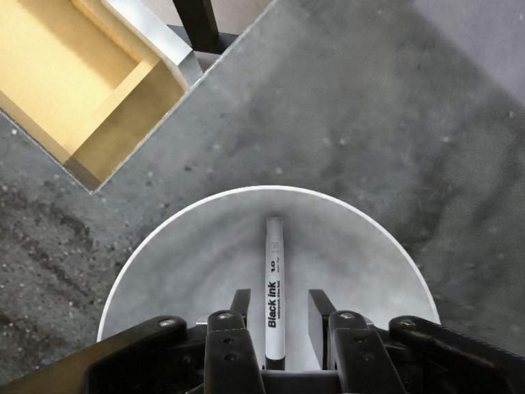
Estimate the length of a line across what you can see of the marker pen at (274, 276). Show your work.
True size ≈ 8.5 cm
Edge pixels: (274, 217), (275, 359)
Size in pixels = √((275 - 274)² + (359 - 217)²) = 142 px
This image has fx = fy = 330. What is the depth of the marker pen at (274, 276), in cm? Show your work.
Distance = focal length × true size / size in pixels = 330 × 8.5 / 142 = 19.8 cm
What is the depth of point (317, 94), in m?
0.234
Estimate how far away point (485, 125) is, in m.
0.234
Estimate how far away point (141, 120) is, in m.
0.364
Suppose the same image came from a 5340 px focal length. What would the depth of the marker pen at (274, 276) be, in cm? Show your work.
Distance = focal length × true size / size in pixels = 5340 × 8.5 / 142 = 319.6 cm
